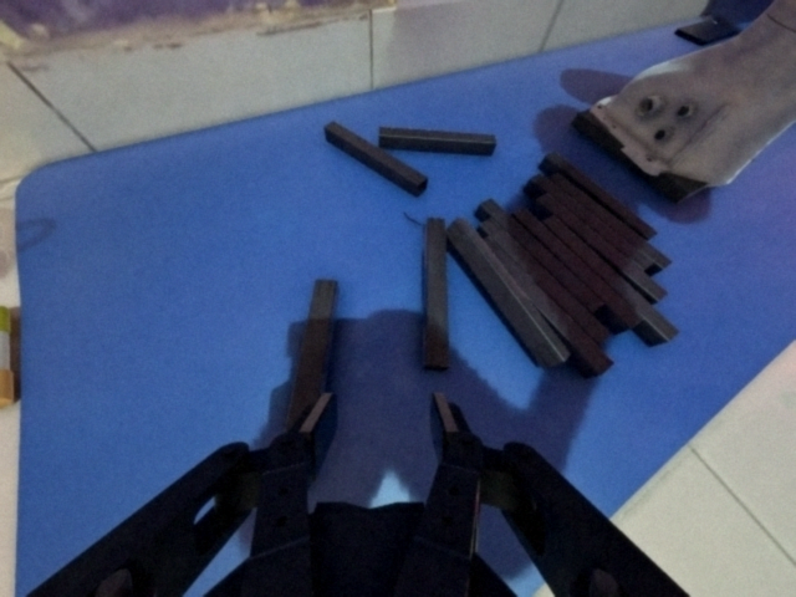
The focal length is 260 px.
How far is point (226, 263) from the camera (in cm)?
27.6
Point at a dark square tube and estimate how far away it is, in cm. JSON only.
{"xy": [321, 328], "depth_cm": 22.7}
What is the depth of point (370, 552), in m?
0.060
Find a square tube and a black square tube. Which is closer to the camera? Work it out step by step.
Square tube: at (623, 319), depth ≈ 25.0 cm
Black square tube: at (409, 134), depth ≈ 36.1 cm
Compare the depths: 25.0 < 36.1
Closer to the camera: square tube
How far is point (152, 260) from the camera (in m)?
0.272
